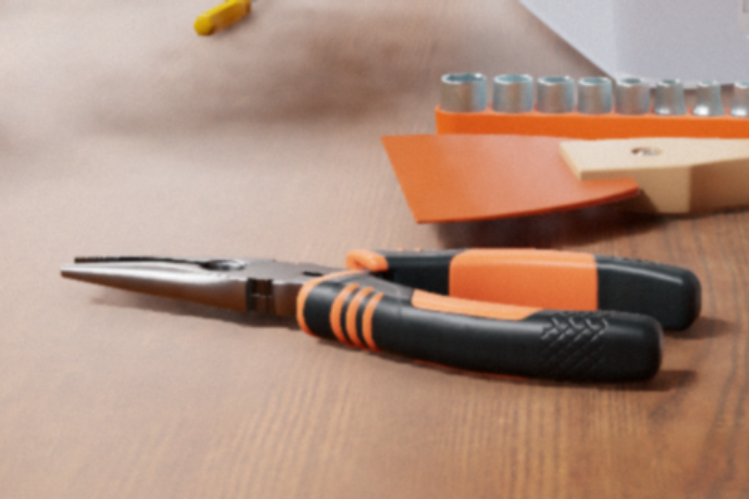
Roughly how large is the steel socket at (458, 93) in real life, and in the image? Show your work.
True span ≈ 1.5 cm
Edge pixels: (440, 93), (486, 93)
Span in pixels = 486 - 440 = 46 px
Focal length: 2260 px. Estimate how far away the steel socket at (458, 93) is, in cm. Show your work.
Distance from the camera = focal length * true span / span in pixels = 2260 * 1.5 / 46 = 73.7 cm
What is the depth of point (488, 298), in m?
0.58
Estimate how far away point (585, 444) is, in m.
0.50
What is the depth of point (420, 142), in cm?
70.6
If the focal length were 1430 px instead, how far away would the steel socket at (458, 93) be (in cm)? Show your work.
Distance from the camera = focal length * true span / span in pixels = 1430 * 1.5 / 46 = 46.6 cm
